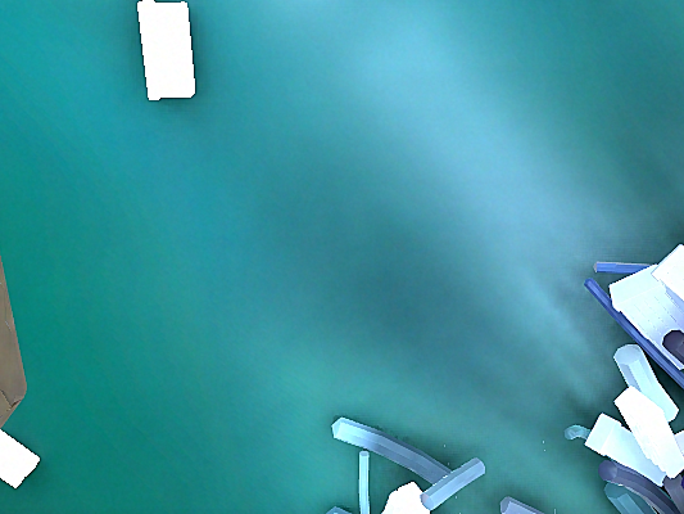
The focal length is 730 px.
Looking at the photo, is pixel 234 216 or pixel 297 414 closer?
pixel 234 216

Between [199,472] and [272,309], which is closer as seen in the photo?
[272,309]

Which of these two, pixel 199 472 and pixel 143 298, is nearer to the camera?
pixel 143 298

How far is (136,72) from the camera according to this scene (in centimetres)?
16.5

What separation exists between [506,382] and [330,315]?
0.166 ft

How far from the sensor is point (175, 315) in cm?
19.0

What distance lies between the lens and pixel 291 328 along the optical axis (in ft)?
0.626

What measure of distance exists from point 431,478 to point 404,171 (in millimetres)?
85

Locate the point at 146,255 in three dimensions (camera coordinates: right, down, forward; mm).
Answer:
(-49, 0, 184)

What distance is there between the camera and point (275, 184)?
0.573ft

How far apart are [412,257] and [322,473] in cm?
7.2

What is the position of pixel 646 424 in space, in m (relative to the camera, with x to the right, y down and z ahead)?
(0.067, 0.037, 0.162)

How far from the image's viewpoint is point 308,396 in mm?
199

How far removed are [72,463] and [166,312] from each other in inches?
2.34

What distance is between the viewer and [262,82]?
165mm

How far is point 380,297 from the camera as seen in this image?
0.186 m

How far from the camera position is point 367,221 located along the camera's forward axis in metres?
0.178
